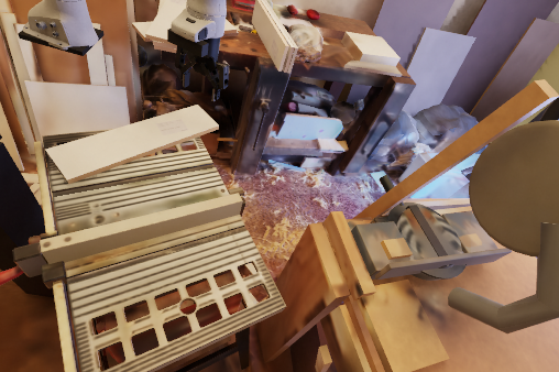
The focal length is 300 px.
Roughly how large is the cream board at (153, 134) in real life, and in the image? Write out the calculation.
Physical size ~ 43.2 cm
Opposite edges: (56, 167), (208, 116)
Size in pixels = sqrt((208 - 56)**2 + (167 - 116)**2) = 160 px
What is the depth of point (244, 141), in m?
1.690
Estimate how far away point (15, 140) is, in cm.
159.5
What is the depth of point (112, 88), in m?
1.576
